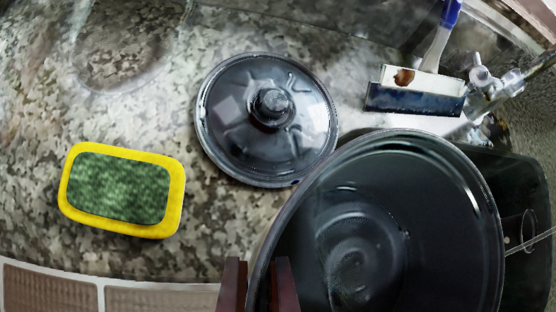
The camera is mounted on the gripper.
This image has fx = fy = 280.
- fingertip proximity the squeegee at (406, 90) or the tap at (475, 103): The squeegee.
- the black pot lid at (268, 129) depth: 231 millimeters.
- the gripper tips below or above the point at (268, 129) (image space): Below.
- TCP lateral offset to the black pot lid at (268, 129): 11 millimeters right.
